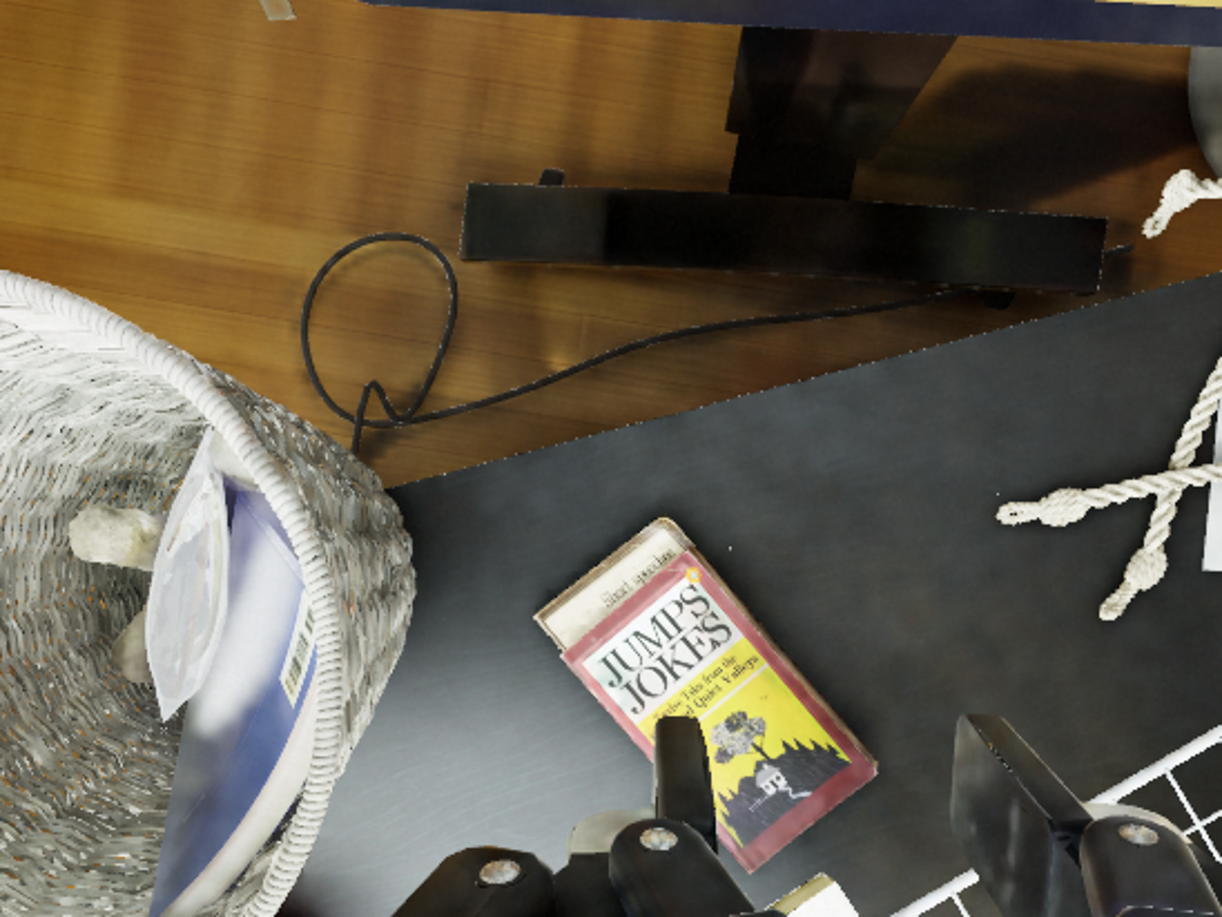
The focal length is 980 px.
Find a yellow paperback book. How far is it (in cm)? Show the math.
Location: (772, 773)
Opposite edges: (626, 600), (816, 822)
Span in pixels = √((816 - 626)² + (822 - 600)²) = 292 px
Actual span ≈ 17.8 cm
Depth = focal length · actual span / span in pixels = 980 · 17.8 / 292 = 59.7 cm
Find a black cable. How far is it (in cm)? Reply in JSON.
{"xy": [440, 355], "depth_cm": 104.8}
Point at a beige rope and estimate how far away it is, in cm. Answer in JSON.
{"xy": [1151, 561], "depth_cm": 59.1}
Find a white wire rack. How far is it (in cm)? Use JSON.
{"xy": [1178, 757], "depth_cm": 42.7}
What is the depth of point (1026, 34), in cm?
40.7
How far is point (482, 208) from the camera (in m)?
0.970
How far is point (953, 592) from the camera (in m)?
0.613
